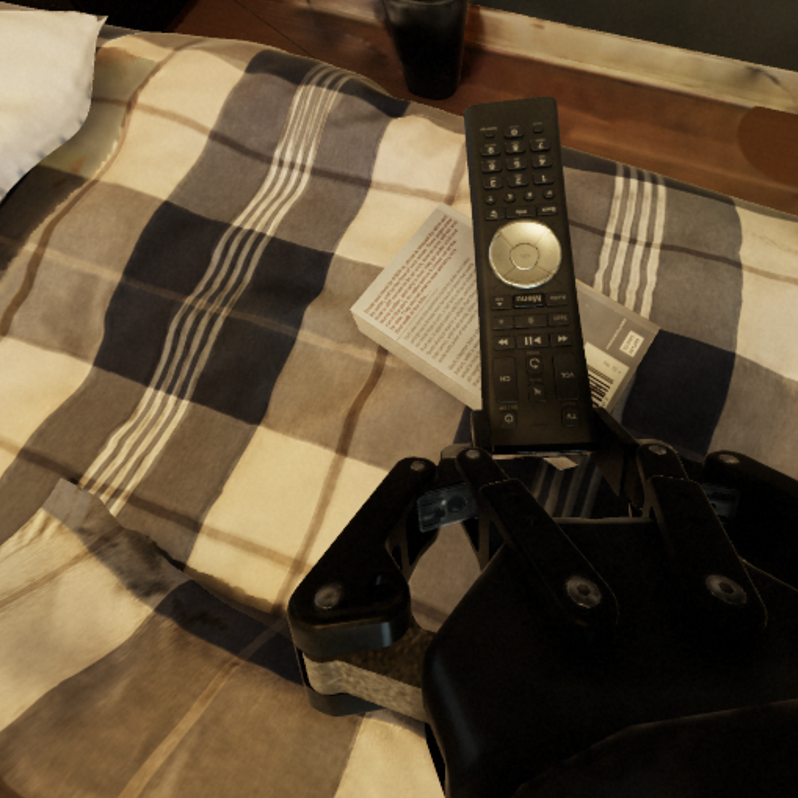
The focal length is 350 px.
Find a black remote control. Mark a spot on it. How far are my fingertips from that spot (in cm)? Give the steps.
Where the fingertips would meet: at (536, 425), depth ≈ 16.4 cm
Black remote control: at (530, 298), depth ≈ 16.1 cm
Forward = object depth − fingertip depth = 16.1 − 16.4 = -0.3 cm
Right of the fingertips ≈ -0.3 cm
Down from the fingertips ≈ -5.8 cm
Total distance = √(forward² + right² + down²) = √((-0.3)² + (-0.3)² + (-5.8)²) = 5.8 cm
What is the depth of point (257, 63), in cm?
33.7
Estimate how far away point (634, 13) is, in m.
1.04
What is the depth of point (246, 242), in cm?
29.8
